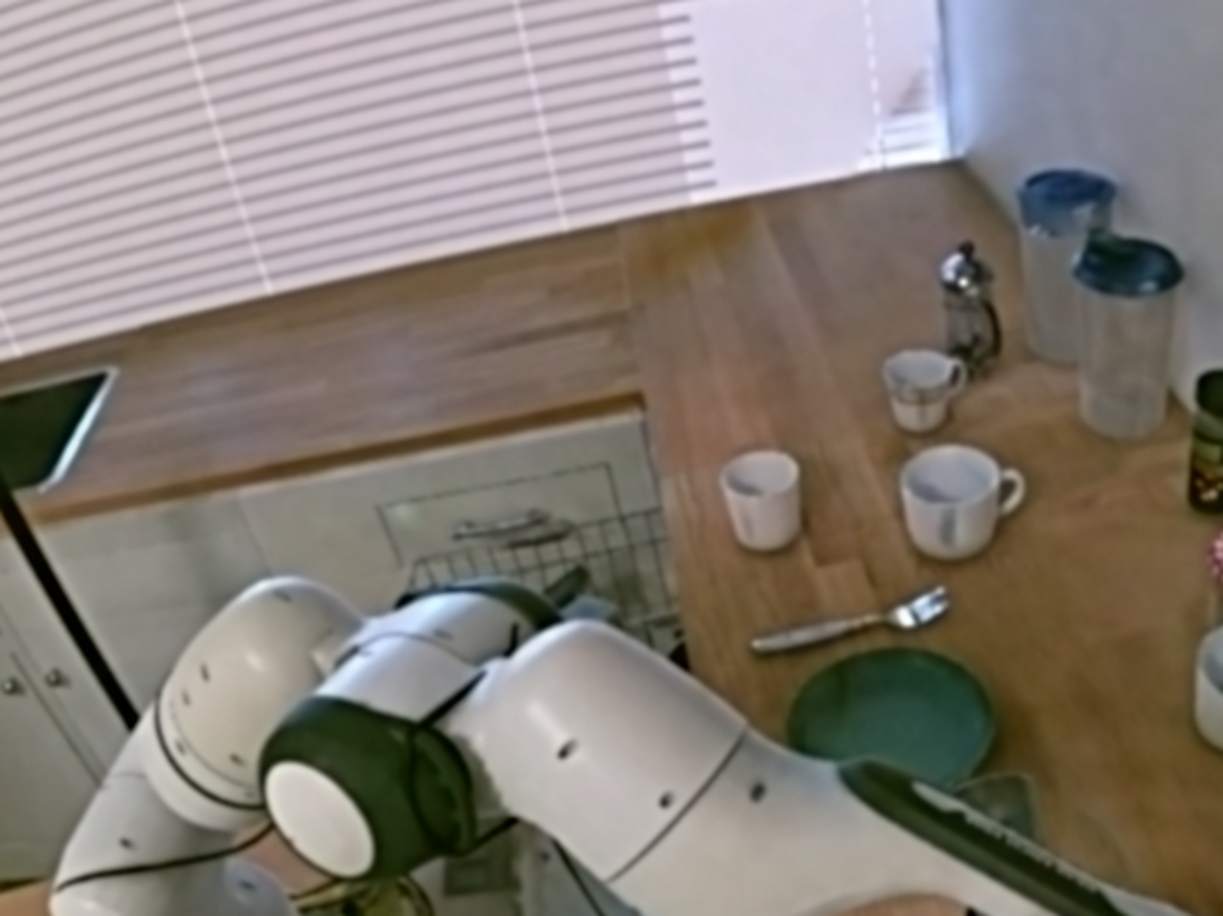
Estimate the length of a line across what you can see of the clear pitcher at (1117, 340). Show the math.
Physical span ≈ 23.6 cm
Edges: (1104, 434), (1132, 237)
Span in pixels = √((1132 − 1104)² + (434 − 237)²) = 199 px
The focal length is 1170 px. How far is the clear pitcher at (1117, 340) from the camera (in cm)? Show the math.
Depth = focal length × physical span ÷ span in pixels = 1170 × 23.6 ÷ 199 = 138.8 cm
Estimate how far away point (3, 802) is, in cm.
189.2
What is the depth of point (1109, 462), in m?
1.308
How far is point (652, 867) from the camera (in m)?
0.515
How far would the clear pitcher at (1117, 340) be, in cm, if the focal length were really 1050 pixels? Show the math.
Depth = focal length × physical span ÷ span in pixels = 1050 × 23.6 ÷ 199 = 124.5 cm
